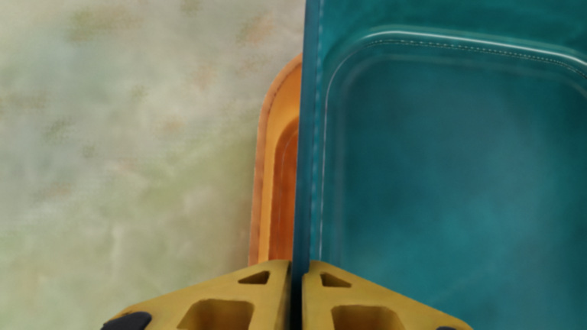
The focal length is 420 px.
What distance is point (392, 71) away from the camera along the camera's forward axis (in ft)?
0.55

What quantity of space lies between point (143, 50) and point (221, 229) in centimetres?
11.7

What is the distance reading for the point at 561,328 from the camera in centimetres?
15.4

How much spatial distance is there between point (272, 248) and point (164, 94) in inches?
4.35

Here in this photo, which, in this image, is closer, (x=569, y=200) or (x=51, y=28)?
(x=569, y=200)

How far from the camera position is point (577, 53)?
0.585ft

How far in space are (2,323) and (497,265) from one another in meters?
0.23

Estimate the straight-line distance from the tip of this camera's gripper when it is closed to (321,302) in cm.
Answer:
2.5

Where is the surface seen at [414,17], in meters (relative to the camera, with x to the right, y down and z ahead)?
(0.047, -0.057, 0.164)

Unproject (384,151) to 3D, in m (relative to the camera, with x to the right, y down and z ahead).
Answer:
(0.034, -0.005, 0.159)

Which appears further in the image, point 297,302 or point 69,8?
point 69,8

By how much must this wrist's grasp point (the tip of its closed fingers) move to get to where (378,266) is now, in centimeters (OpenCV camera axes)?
(2.9, 1.0, 5.3)

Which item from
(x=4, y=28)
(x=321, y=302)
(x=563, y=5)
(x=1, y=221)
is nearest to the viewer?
(x=321, y=302)

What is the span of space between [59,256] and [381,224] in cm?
16.9

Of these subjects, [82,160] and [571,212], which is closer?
[571,212]

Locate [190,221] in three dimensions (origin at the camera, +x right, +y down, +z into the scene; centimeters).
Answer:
(-5.7, 3.1, 23.4)

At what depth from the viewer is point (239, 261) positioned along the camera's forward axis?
0.23m

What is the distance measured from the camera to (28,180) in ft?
0.74

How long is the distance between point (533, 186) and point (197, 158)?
0.555 feet

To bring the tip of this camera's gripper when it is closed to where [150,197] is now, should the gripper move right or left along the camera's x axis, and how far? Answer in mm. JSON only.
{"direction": "left", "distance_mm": 81}

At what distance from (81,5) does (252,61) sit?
10.7cm

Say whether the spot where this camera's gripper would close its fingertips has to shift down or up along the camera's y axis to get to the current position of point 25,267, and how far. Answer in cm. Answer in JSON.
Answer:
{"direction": "down", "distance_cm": 2.7}

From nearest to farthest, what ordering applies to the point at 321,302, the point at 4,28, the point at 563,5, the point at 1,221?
the point at 321,302
the point at 563,5
the point at 1,221
the point at 4,28

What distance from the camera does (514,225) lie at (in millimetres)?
161

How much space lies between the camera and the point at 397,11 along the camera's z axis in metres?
0.16

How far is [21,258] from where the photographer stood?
0.21m

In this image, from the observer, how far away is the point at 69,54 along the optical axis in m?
0.24
